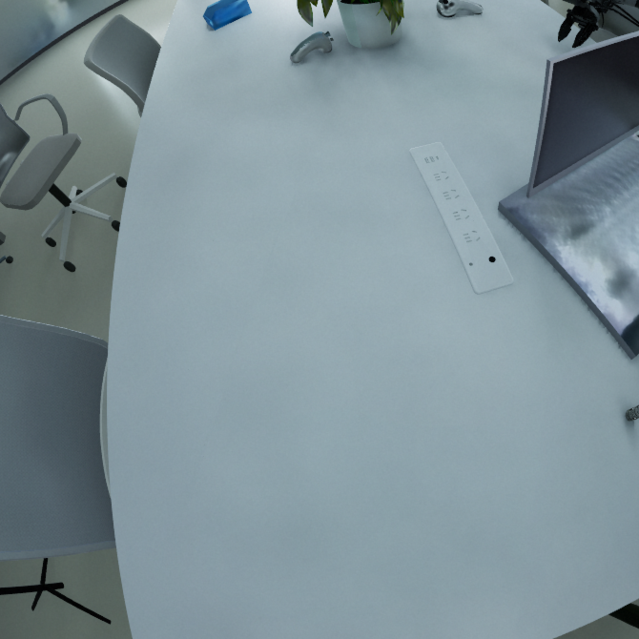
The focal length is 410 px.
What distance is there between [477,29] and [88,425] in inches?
50.60

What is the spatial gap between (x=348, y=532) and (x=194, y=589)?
0.750 feet

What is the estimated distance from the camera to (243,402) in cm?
53.2

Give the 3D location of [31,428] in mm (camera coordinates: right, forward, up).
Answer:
(-532, 601, -202)

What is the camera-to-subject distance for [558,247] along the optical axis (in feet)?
1.615

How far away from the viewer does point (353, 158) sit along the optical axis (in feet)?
2.176

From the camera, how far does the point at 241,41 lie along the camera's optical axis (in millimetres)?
971

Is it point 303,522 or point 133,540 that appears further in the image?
point 133,540

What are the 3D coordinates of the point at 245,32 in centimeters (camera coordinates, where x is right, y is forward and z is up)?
(-22.8, 99.5, 85.9)

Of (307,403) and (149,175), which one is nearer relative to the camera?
(307,403)

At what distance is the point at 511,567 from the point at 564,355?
10.70 inches

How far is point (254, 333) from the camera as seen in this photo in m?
0.570

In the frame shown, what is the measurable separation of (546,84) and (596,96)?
138 mm

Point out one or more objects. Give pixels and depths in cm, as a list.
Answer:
- laptop [597,103]: 40.2 cm
- white socket strip [459,216]: 56.5 cm

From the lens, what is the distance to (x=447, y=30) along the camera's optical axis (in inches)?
31.17

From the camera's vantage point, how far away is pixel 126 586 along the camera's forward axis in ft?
1.499

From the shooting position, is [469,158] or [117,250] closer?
[469,158]

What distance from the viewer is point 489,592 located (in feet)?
1.197
